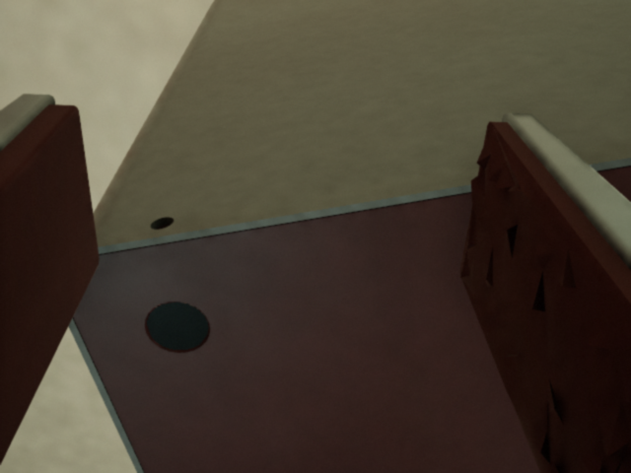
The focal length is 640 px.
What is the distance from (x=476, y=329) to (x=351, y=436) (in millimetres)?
38

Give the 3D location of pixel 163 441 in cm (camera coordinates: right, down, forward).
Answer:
(-3.4, 4.6, 14.3)

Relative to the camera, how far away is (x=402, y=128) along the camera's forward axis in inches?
5.50

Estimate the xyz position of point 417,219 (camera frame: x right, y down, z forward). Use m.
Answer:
(0.018, -0.003, 0.116)

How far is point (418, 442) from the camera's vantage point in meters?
0.146

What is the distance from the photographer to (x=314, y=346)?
131 mm

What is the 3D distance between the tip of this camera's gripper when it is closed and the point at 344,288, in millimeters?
48

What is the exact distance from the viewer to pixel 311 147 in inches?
5.50

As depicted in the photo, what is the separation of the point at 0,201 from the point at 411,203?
7.5 cm

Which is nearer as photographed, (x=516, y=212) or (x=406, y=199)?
(x=516, y=212)

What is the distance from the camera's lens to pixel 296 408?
0.139m

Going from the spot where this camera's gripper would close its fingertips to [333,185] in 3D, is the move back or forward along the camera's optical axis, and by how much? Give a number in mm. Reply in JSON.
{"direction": "forward", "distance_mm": 43}

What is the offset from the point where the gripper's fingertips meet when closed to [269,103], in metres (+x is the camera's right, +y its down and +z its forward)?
(-0.008, -0.030, 0.091)

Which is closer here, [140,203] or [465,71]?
[140,203]

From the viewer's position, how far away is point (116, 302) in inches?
4.87

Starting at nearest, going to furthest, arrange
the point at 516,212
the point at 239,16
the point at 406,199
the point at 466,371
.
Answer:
the point at 516,212 < the point at 406,199 < the point at 466,371 < the point at 239,16

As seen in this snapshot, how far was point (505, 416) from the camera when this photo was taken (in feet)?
0.466

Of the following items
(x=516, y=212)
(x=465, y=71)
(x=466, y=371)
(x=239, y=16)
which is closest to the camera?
(x=516, y=212)

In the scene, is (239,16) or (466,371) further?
(239,16)

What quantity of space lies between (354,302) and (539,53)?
0.089 m

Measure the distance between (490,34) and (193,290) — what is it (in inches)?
4.78

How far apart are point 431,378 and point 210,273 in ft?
0.171

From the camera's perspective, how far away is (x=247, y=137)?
0.152 m

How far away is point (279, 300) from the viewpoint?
12.4 centimetres

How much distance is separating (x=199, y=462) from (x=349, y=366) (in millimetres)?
44

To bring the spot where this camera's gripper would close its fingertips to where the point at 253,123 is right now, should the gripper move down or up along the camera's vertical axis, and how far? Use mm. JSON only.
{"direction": "up", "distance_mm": 23}

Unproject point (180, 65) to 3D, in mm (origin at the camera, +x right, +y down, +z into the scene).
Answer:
(-47, -60, 225)
